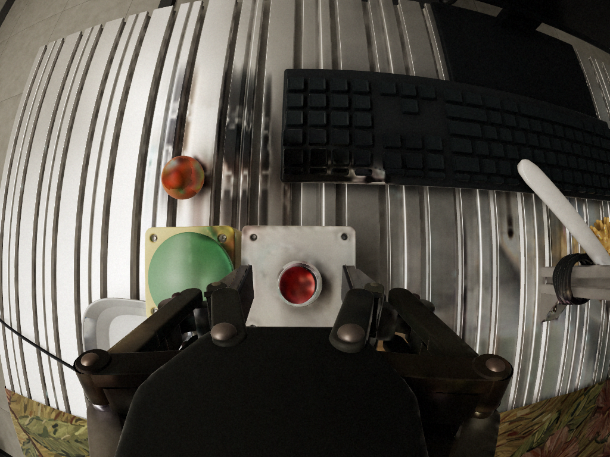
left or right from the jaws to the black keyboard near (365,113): right
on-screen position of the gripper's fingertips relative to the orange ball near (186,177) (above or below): below
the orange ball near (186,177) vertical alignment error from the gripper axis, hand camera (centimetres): 5.0 up
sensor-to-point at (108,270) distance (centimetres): 27.5
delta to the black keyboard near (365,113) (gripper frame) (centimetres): 5.9 right, 10.4 up, 12.2 forward
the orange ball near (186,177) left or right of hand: left
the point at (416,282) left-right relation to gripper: right
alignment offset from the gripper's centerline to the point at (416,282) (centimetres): 10.7 right, 4.7 down
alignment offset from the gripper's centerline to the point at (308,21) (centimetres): 0.8 right, 22.5 up
